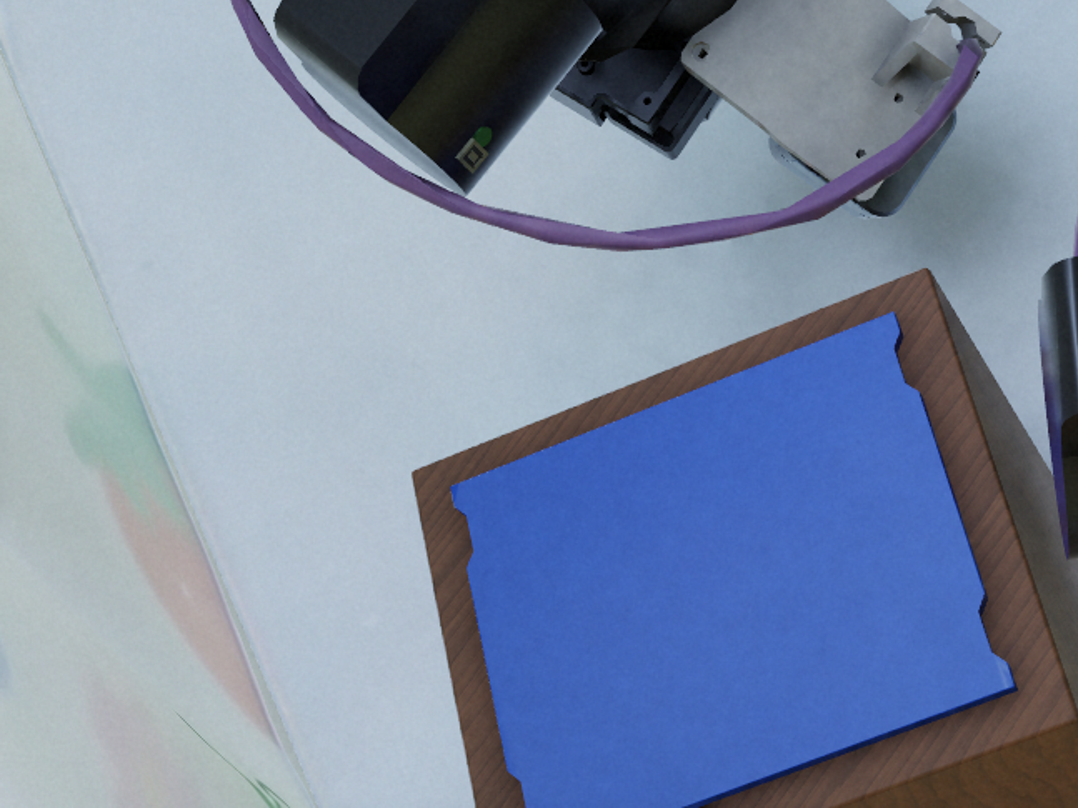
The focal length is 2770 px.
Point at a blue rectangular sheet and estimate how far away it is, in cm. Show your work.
Position in the image: (842, 583)
Endpoints: (488, 671), (956, 501)
Size in pixels = √((956 − 488)² + (671 − 501)²) = 498 px
True size ≈ 13.0 cm
Distance = focal length × true size / size in pixels = 2770 × 13.0 / 498 = 72.3 cm
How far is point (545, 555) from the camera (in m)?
0.728
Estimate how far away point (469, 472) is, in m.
0.754
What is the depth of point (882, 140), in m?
0.803
